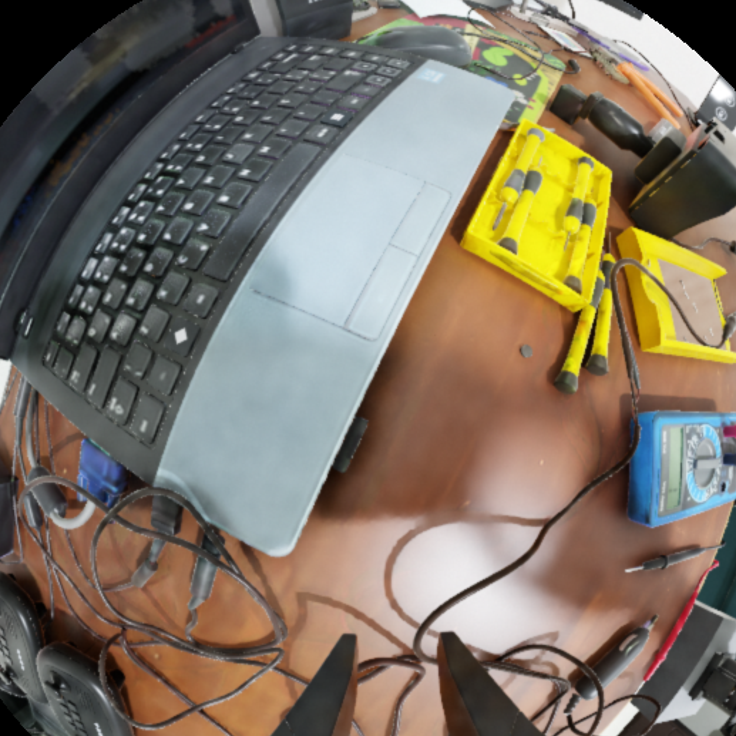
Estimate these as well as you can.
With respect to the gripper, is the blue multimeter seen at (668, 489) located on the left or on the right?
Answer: right
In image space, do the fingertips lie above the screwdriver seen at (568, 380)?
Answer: no
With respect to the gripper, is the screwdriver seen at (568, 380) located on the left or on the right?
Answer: right
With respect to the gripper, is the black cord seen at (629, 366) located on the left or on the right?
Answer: right
